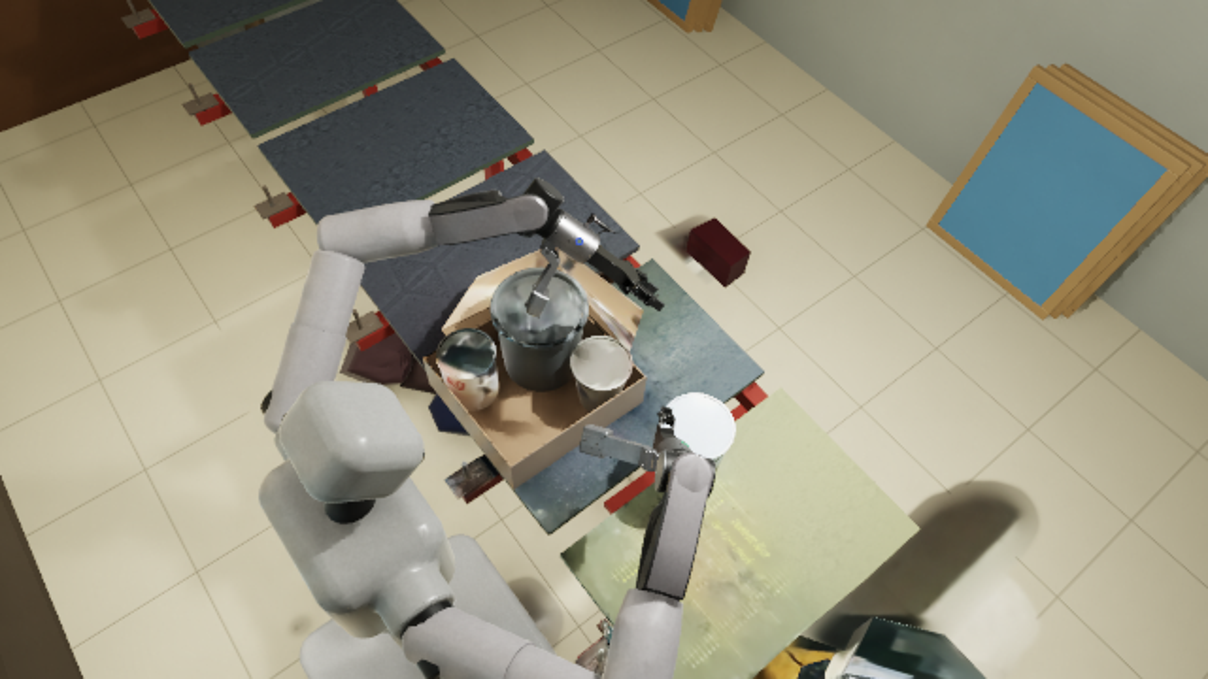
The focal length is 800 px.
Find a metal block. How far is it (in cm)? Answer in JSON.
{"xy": [465, 485], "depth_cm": 161.9}
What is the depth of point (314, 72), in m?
2.237
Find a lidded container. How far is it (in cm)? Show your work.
Pixel: (472, 347)
Edges: (441, 371), (496, 367)
Apparent span = √((496 − 441)² + (371 − 367)²) = 55 px
True span ≈ 10.6 cm
Depth = focal length × true span / apparent span = 800 × 10.6 / 55 = 154.2 cm
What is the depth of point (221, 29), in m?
2.324
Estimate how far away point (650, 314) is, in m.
1.845
